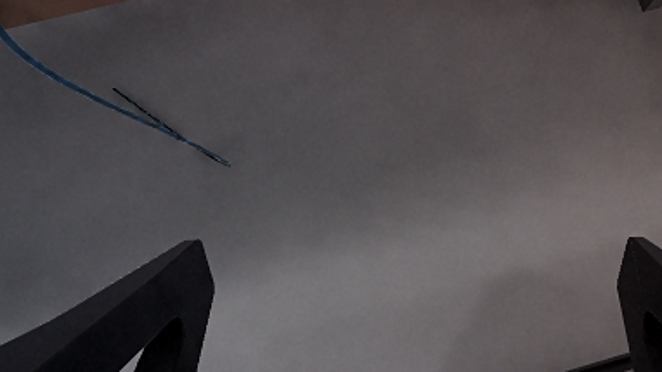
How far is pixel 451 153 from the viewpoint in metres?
1.040

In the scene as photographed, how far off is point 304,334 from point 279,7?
60.8 cm

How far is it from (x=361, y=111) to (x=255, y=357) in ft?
1.533

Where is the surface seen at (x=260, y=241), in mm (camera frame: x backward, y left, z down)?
(-1081, 113, 96)

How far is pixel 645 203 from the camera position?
3.157ft

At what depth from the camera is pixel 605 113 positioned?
0.996 m

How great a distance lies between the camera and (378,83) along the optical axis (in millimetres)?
1081

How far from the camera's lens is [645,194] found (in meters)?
0.964

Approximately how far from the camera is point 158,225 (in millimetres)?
1118

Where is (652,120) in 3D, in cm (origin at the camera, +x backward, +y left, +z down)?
(-97.8, -60.1, -12.2)

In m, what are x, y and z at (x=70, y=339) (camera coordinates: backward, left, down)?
(-0.083, 0.032, 0.019)

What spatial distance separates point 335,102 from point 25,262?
1.967 feet

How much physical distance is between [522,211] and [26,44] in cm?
96.9

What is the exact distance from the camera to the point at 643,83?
989 millimetres

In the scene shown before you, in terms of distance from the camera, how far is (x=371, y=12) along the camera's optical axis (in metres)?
1.102

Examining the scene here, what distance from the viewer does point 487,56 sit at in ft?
3.447
